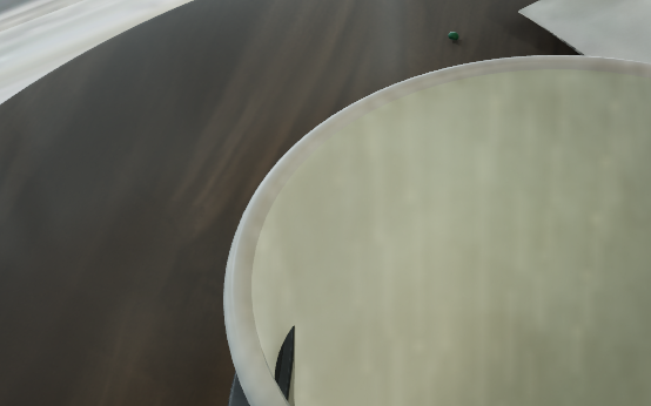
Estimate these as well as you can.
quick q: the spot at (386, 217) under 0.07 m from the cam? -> No
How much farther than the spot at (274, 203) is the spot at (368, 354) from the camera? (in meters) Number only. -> 0.038
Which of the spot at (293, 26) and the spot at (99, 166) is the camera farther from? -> spot at (293, 26)
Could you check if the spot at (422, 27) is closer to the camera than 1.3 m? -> Yes
